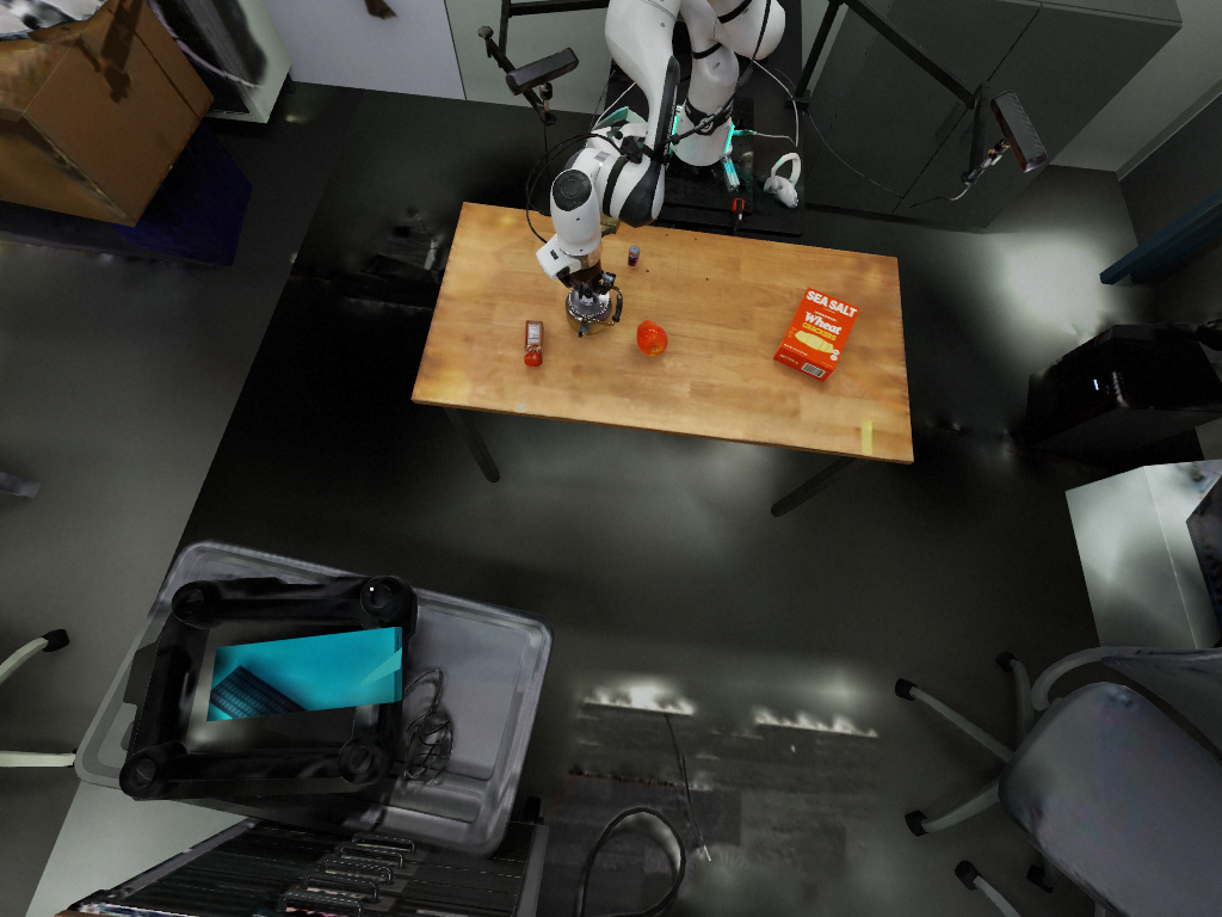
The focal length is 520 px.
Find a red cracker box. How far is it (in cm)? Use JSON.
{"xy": [813, 343], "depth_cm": 125.4}
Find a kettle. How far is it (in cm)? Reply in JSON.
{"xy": [582, 325], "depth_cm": 124.8}
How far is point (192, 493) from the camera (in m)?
1.899
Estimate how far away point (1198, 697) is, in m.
1.231
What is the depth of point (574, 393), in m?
1.246
